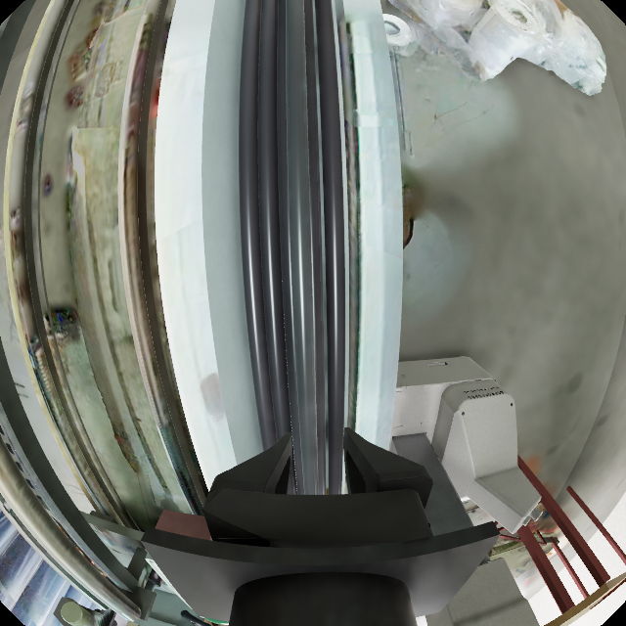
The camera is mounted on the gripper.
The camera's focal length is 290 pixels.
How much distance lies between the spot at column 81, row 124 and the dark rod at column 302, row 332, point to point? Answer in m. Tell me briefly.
Looks like 0.417 m.

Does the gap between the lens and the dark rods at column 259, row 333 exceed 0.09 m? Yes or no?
yes

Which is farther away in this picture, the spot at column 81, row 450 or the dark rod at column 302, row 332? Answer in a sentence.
The spot at column 81, row 450 sits farther back.

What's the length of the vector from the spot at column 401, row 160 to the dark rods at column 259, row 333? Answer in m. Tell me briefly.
Close to 0.927 m.

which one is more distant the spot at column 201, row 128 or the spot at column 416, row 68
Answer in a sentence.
The spot at column 416, row 68 is more distant.

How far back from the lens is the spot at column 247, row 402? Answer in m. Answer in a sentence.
Its depth is about 0.230 m.

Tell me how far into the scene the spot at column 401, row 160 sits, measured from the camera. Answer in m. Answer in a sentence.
The depth is 0.890 m.

